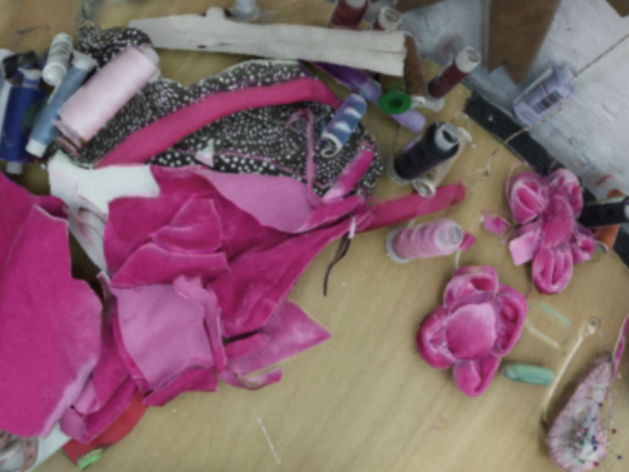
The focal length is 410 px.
> pixel (201, 397) vs pixel (506, 428), which is further away
Looks like pixel (506, 428).
> How far back from the lens is the pale pink pincushion at (574, 419)? Measure in inches.
10.0 inches or so.
> From the camera, how far is the pink fabric flower at (540, 244)? Measure in inches.
Its depth is about 10.6 inches.
> checking depth order, pixel (233, 373) or pixel (3, 340) nearer the camera?
It looks like pixel (3, 340) is nearer.
> Taking depth into account, what's the distance between the pale pink pincushion at (574, 419) and the pink fabric flower at (540, 244)? Measure in inches.
~5.5 inches
> What's the length of the vector from pixel (9, 120) to pixel (201, 397)? Measure in inches.
approx 8.1 inches
